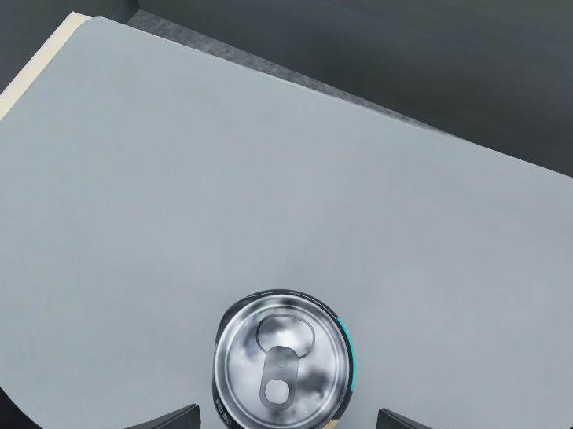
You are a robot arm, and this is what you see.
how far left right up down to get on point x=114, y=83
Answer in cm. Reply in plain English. Correction is 17.0 centimetres to the left and 12.4 centimetres up.
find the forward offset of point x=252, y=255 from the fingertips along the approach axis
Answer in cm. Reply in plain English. 14.0 centimetres along the approach axis.
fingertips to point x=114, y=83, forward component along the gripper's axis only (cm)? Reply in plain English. 25.6 centimetres along the approach axis.
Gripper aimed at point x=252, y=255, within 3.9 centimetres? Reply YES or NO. YES
